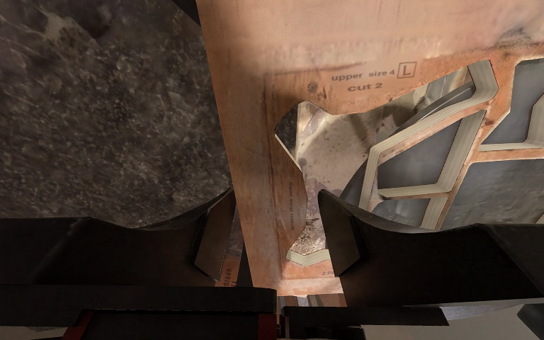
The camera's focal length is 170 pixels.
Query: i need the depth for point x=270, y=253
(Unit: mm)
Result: 160
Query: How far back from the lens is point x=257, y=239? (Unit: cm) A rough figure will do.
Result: 15
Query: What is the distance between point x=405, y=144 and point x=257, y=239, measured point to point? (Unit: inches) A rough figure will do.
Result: 5
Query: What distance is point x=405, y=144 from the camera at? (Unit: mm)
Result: 114
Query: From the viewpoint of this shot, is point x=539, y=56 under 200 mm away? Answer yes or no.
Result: Yes
